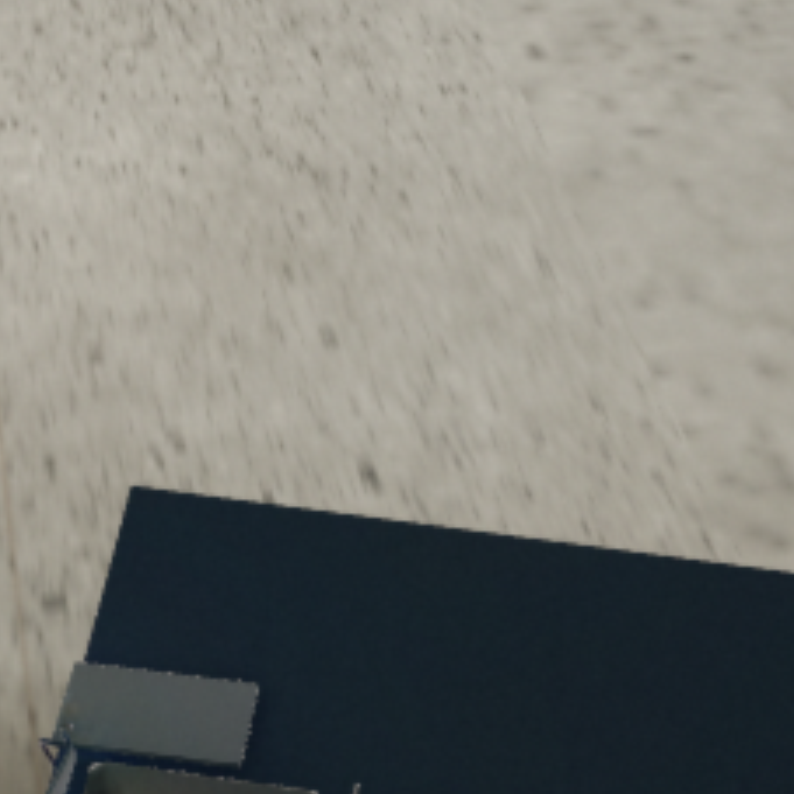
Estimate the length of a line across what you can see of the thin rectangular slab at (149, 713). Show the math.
Physical size ≈ 15.0 cm
Edges: (63, 703), (251, 726)
Size in the image = √((251 − 63)² + (726 − 703)²) = 189 px
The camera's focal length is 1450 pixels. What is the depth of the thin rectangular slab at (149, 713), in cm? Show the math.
Depth = focal length × physical size ÷ size in the image = 1450 × 15.0 ÷ 189 = 115.1 cm
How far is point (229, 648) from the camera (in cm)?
119.1
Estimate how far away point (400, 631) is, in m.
1.205
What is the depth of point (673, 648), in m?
1.200
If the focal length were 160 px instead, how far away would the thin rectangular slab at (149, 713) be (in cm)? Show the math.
Depth = focal length × physical size ÷ size in the image = 160 × 15.0 ÷ 189 = 12.7 cm
